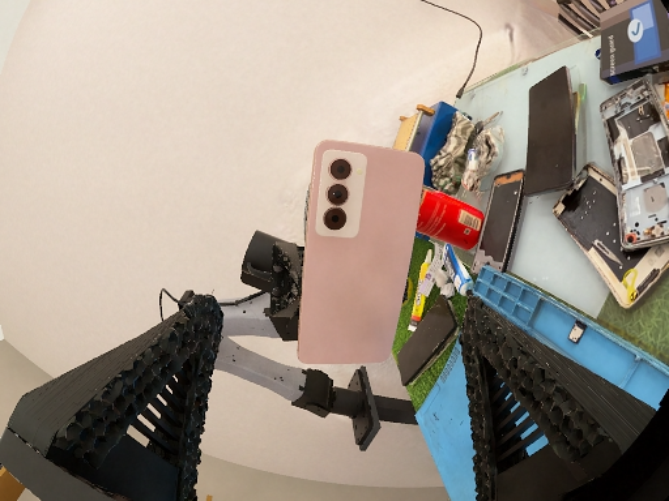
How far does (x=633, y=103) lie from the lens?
0.144 m

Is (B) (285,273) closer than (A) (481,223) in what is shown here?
Yes

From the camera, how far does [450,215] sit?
379 mm

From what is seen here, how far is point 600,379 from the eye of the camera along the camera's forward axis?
43 mm

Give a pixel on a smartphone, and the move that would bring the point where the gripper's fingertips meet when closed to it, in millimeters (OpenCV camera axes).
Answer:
[354,262], offset (11, -14, 90)

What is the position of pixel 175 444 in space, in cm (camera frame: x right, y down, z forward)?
(-5.2, 6.3, 7.2)

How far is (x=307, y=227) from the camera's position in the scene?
0.183 m

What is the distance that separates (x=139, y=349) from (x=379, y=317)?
0.560 ft

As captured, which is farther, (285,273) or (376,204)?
(285,273)

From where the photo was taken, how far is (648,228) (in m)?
0.130

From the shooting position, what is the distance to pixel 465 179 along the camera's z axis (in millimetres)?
442

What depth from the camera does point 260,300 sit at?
41.9cm

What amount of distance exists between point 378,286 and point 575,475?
17.1 cm

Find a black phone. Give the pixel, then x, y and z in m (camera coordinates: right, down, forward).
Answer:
(558,171), at (0.230, -0.081, 0.233)

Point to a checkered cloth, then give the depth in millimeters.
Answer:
(444,162), 500 millimeters

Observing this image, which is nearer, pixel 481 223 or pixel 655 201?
pixel 655 201

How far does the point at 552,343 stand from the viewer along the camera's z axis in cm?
21.1

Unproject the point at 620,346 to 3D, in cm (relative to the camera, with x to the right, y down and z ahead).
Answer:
(21.5, 7.2, 13.8)

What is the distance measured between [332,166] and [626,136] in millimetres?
270

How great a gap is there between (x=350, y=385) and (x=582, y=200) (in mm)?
634
